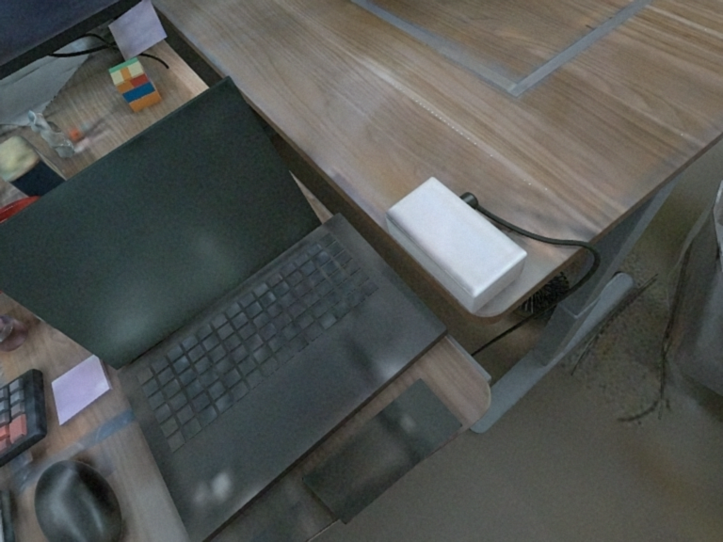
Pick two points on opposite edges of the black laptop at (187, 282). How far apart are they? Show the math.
True span ≈ 37.4 cm
Opposite edges: (87, 166), (324, 441)
Apparent span = √((324 - 87)² + (441 - 166)²) = 363 px
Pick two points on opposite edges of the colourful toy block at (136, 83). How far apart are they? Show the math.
True span ≈ 5.5 cm
Opposite edges: (120, 92), (149, 77)
Apparent span = √((149 - 120)² + (92 - 77)²) = 33 px
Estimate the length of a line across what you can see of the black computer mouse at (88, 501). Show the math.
True span ≈ 8.3 cm
Opposite edges: (33, 501), (118, 501)
Apparent span = 118 - 33 = 85 px
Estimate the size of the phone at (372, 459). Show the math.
True span ≈ 15.1 cm
Opposite edges: (323, 502), (441, 401)
Apparent span = √((441 - 323)² + (502 - 401)²) = 155 px
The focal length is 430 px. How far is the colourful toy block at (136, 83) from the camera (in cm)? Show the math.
Depth = focal length × true span / apparent span = 430 × 5.5 / 33 = 71.7 cm
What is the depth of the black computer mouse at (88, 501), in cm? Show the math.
Depth = focal length × true span / apparent span = 430 × 8.3 / 85 = 42.0 cm
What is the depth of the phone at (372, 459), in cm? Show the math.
Depth = focal length × true span / apparent span = 430 × 15.1 / 155 = 41.9 cm
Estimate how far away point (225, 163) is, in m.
0.50
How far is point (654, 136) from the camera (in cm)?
51.3
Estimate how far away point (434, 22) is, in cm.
69.2
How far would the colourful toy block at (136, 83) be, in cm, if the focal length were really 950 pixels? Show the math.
Depth = focal length × true span / apparent span = 950 × 5.5 / 33 = 158.3 cm
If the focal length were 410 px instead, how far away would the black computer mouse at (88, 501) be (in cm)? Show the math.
Depth = focal length × true span / apparent span = 410 × 8.3 / 85 = 40.0 cm
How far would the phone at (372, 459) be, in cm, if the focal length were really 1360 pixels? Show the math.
Depth = focal length × true span / apparent span = 1360 × 15.1 / 155 = 132.5 cm
